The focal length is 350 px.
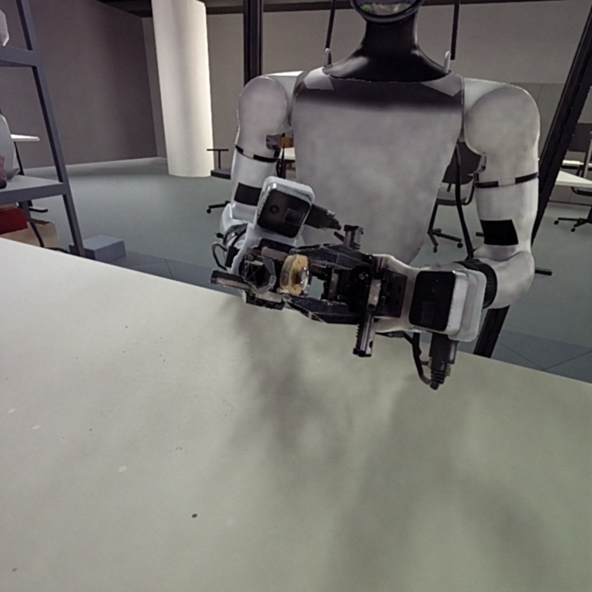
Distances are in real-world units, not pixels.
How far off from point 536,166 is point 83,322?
585 millimetres

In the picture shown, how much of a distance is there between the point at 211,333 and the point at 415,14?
0.435 metres

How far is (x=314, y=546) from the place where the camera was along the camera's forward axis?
9.01 inches

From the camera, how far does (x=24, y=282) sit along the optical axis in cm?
55.0

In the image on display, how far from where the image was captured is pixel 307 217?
340 millimetres

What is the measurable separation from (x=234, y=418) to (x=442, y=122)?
0.386 metres

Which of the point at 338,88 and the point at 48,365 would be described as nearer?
the point at 48,365

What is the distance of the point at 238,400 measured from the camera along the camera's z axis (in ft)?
1.130

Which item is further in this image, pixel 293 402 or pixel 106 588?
pixel 293 402

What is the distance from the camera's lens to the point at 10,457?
0.275m

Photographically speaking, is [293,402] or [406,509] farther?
[293,402]

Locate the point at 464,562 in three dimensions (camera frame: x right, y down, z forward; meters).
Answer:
(0.109, 0.172, 0.226)

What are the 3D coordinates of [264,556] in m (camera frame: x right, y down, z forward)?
(-0.020, 0.166, 0.222)

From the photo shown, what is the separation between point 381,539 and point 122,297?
18.00 inches

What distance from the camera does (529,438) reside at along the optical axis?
12.63 inches

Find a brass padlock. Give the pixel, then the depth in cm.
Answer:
(297, 281), 20.8 cm

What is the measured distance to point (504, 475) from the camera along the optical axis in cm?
28.5

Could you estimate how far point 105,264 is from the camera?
0.631m
